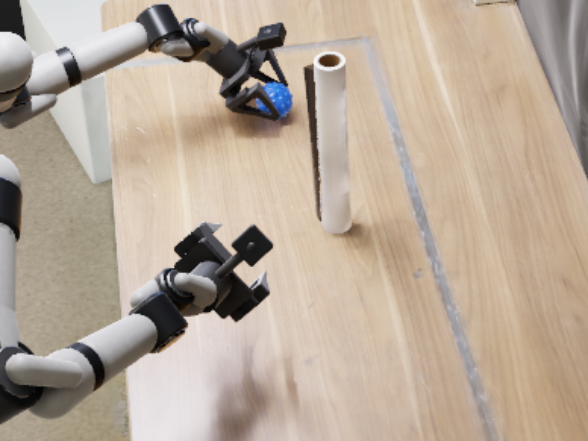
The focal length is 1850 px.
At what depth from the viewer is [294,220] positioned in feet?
9.447

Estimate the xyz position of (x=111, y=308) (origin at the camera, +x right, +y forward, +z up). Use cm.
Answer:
(-39.7, 402.7, -19.2)

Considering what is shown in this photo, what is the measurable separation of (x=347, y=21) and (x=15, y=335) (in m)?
1.281

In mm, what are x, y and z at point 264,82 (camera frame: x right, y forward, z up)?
(-49, 3103, 231)

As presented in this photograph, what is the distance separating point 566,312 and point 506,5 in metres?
0.787

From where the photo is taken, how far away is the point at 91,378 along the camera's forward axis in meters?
2.234

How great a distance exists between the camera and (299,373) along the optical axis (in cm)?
262.7

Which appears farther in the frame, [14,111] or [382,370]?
[14,111]

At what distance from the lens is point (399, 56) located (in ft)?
10.484

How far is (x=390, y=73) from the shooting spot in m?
3.160

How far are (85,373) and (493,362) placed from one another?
26.10 inches

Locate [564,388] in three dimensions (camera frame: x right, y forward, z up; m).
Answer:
(0.367, 2.586, -0.229)

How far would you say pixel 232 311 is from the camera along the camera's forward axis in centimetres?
253.3

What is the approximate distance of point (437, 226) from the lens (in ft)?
9.363

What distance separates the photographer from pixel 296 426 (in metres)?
2.550

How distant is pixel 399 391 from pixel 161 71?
863 mm

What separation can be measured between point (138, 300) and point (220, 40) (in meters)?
0.725

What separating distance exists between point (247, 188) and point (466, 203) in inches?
13.45

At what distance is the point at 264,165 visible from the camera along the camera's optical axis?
9.794 ft
